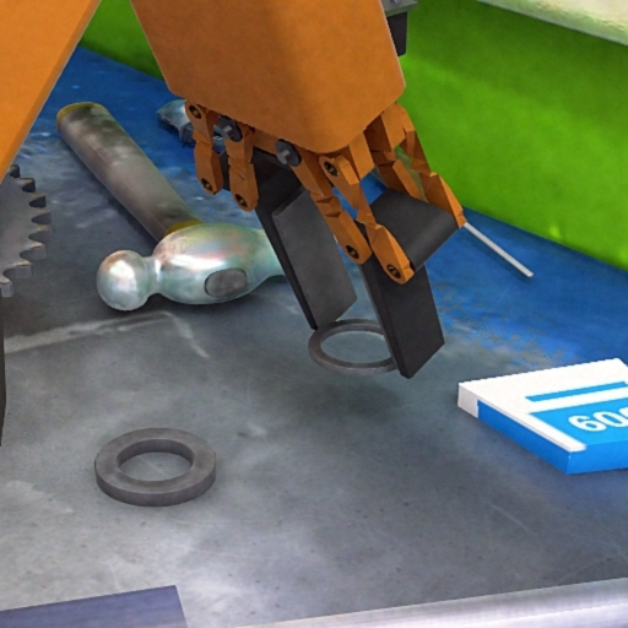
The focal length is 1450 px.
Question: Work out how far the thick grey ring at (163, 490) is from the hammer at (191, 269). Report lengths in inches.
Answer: 5.6 inches

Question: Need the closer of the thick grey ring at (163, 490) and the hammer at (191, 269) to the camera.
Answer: the thick grey ring

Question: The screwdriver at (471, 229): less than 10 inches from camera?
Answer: nope

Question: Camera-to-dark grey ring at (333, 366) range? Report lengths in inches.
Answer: 21.0 inches

